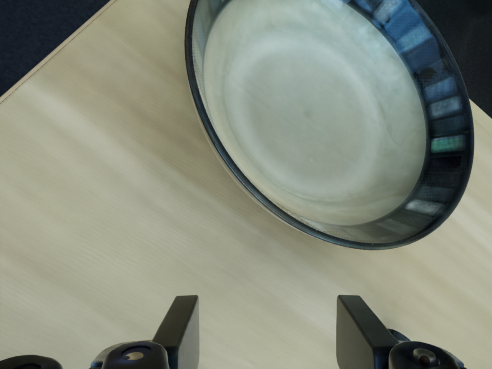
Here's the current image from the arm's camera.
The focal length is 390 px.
Distance from the fingertips to the bowl at pixel (386,167): 0.188 m.
In the gripper's frame, point (198,94) sits relative to its pointing line, up or down, at 0.084 m up.
The depth of point (220,223) is 0.236 m.
The left-right offset of point (198,94) with respect to the end effector is 0.029 m to the left.
The arm's lateral step to align the jaws with point (491,321) is 0.186 m to the right.
For a straight-on approach to point (220,223), shift the end effector 0.022 m to the left and 0.015 m up.
Measured along the approach axis, the fingertips are short of point (491,321) by 0.178 m.
In the gripper's forward direction, the gap from the tips to point (198,94) measures 0.063 m.
